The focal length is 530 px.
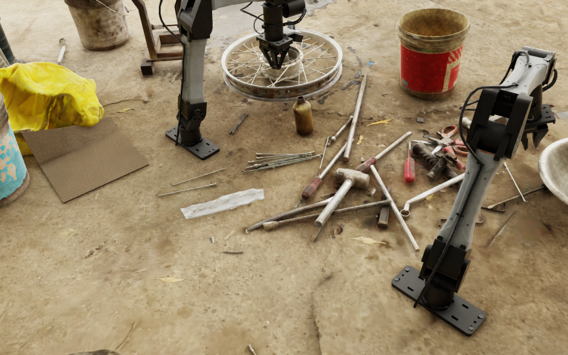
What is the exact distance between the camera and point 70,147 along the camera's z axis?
1648 millimetres

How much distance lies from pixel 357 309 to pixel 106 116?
111.4cm

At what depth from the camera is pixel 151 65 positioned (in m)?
1.96

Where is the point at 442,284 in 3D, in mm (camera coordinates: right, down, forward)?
(323, 218, 1091)

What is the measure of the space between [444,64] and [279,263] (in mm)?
842

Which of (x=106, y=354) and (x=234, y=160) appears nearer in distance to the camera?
(x=106, y=354)

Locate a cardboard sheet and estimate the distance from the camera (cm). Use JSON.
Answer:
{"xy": [73, 154], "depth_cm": 164.2}

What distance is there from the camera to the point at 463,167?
1.45m

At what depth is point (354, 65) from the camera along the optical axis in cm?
193.7

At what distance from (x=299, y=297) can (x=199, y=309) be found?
223 millimetres

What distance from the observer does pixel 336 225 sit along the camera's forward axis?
135.6cm

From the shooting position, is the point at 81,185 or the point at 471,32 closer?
the point at 81,185

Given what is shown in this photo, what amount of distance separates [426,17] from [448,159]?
0.58 m

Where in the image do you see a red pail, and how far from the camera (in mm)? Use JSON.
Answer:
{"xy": [436, 53], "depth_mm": 1624}

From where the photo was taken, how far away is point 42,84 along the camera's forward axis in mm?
1658

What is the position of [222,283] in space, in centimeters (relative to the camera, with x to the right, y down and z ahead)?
(-14.2, 24.4, 123.1)

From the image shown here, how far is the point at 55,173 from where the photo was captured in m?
1.57

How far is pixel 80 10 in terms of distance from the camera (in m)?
2.04

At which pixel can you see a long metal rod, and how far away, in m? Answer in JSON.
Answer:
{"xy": [362, 86], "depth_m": 1.796}

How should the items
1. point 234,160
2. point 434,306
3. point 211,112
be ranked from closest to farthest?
point 434,306 < point 234,160 < point 211,112
